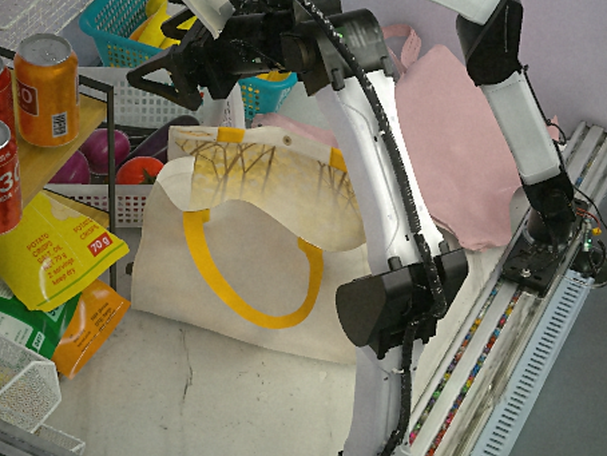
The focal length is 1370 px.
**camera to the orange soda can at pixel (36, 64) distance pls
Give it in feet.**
4.7 feet

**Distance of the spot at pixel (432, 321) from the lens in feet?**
4.4 feet

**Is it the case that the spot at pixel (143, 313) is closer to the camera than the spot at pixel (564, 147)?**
yep

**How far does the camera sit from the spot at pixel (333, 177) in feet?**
5.8 feet

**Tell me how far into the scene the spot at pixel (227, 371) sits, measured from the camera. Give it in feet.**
5.8 feet

